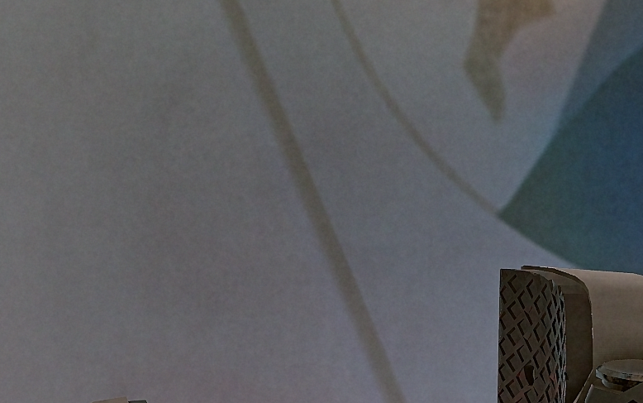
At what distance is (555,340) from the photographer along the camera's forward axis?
0.118m

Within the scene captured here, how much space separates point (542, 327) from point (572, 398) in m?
0.015

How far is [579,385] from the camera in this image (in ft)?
0.355

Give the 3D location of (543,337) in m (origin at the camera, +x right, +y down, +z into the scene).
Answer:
(0.024, 0.015, 0.122)

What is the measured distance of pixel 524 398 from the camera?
0.414 feet

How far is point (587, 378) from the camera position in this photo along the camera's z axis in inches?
4.26

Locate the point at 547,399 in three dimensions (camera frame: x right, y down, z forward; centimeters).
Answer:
(2.4, 2.1, 12.1)

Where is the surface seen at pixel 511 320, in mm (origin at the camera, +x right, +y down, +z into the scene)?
(21, 14, 128)

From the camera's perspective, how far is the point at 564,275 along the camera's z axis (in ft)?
0.400

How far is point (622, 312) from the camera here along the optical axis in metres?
0.111

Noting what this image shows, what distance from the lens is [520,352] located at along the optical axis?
127mm

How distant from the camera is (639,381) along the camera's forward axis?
9.6 centimetres

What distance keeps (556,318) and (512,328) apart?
0.011 meters

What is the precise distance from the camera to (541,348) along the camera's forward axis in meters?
0.122

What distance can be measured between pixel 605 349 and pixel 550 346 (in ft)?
0.039
